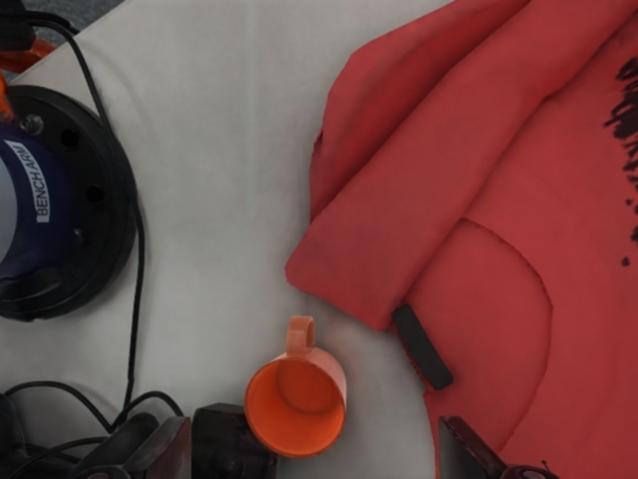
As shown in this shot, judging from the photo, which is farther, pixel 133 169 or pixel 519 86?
pixel 133 169

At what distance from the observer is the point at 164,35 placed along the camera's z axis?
29.0 cm

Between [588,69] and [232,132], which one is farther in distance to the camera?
[232,132]

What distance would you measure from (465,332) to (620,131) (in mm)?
135

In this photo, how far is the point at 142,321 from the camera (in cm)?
31.2

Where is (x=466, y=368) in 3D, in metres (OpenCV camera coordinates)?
(0.085, 0.075, 0.266)

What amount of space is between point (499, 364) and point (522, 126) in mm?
133

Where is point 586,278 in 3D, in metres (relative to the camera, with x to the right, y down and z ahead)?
(0.144, 0.021, 0.248)

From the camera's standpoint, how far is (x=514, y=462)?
0.863 feet

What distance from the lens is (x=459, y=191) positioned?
24.6 centimetres

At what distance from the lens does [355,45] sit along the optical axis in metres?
0.267

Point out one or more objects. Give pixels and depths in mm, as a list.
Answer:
- orange toy cup (299,410): 294 mm

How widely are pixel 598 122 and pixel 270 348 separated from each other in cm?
22.9

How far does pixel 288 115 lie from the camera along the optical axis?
27.9 cm

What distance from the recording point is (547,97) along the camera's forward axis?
0.776ft

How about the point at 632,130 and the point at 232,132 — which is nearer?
the point at 632,130

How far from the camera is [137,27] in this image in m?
0.293

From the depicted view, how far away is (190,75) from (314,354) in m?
0.191
